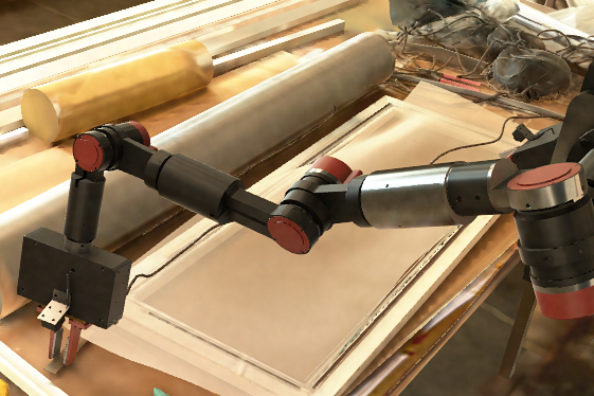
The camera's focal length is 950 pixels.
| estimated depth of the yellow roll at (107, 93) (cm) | 187 |
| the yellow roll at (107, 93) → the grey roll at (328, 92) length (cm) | 46 |
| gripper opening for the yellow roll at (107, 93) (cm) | 11 |
